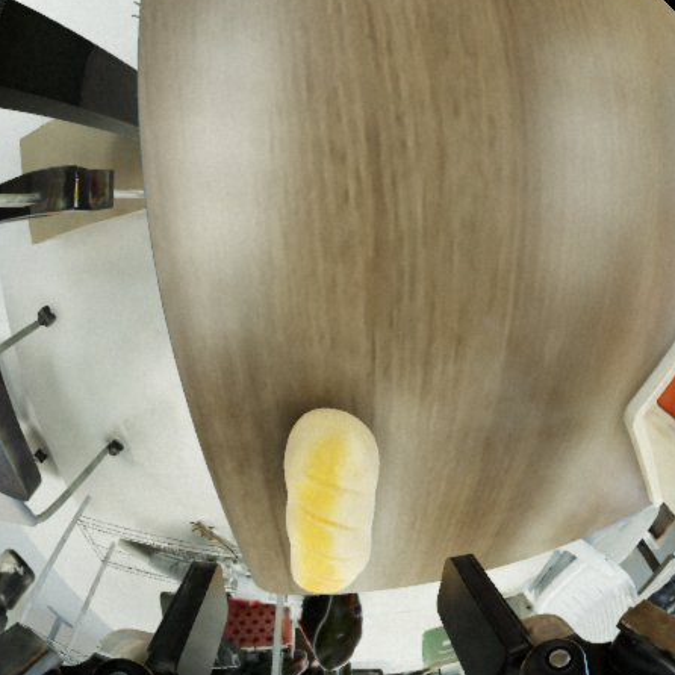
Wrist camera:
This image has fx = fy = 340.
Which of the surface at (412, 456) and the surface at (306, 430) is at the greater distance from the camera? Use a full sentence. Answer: As for the surface at (412, 456) and the surface at (306, 430), the farther away is the surface at (412, 456).
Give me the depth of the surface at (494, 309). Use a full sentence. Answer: In this image, the depth of the surface at (494, 309) is roughly 96 mm.
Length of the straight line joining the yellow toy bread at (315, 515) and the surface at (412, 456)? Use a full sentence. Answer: The surface at (412, 456) lies at a distance from the yellow toy bread at (315, 515) of about 42 mm.
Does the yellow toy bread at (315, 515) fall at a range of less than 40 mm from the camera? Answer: no
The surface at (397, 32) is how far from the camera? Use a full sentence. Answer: The camera sees the surface at (397, 32) at a depth of 65 mm.
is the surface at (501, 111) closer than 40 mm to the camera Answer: no
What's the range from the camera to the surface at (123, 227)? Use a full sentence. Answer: The estimated depth of the surface at (123, 227) from the camera is 723 mm.
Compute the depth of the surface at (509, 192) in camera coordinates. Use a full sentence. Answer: The z-distance from the camera to the surface at (509, 192) is 83 mm.
